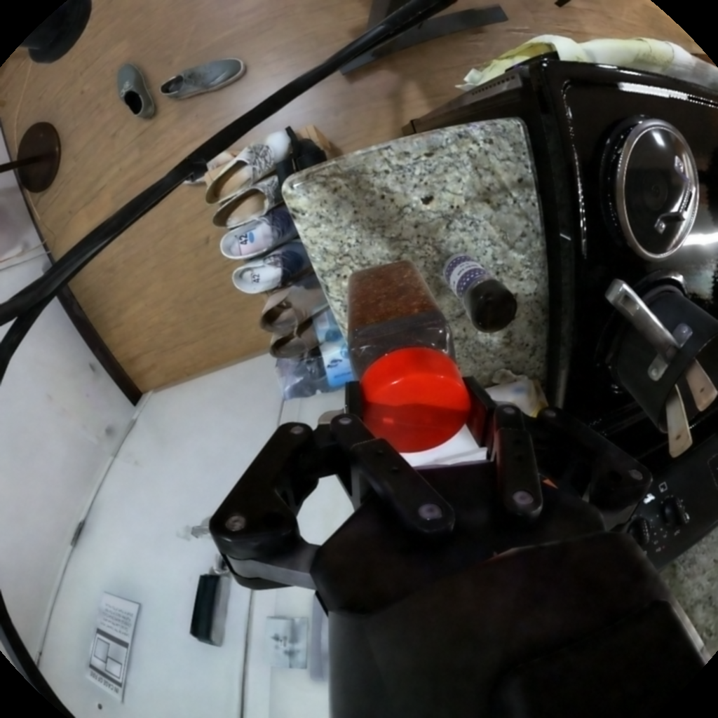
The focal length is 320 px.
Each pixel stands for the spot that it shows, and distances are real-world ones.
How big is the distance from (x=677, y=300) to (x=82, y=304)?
2117mm

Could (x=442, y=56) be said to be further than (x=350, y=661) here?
Yes

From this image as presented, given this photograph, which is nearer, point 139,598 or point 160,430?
point 139,598

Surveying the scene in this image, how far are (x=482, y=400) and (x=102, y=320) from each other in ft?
5.960

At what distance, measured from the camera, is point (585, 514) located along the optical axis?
66 millimetres

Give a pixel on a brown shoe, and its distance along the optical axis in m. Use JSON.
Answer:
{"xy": [274, 317], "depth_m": 0.758}

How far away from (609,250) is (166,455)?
1352 millimetres

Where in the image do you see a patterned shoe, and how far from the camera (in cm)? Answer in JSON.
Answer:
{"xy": [226, 217], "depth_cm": 65.7}

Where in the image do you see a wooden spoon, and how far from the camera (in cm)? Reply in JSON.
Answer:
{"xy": [696, 381], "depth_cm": 19.1}

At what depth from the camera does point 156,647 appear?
421 mm

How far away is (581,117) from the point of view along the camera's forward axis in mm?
199

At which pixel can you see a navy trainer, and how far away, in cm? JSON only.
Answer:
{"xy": [273, 231], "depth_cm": 64.3}

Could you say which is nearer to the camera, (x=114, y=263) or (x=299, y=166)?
(x=299, y=166)

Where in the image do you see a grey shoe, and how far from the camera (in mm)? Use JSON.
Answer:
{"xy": [186, 80], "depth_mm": 666}

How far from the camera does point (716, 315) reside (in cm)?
32.8

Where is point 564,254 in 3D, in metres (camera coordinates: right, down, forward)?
(0.236, -0.119, 0.299)

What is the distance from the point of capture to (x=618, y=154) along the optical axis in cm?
21.0

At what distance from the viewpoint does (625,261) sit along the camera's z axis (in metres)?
0.288

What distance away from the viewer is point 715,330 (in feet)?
0.672

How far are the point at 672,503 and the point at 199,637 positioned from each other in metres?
0.899

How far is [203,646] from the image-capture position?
42.7 centimetres

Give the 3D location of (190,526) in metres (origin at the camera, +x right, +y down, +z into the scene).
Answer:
(-0.471, 0.469, 0.718)

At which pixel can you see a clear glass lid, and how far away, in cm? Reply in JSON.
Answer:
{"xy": [648, 214], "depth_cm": 22.2}
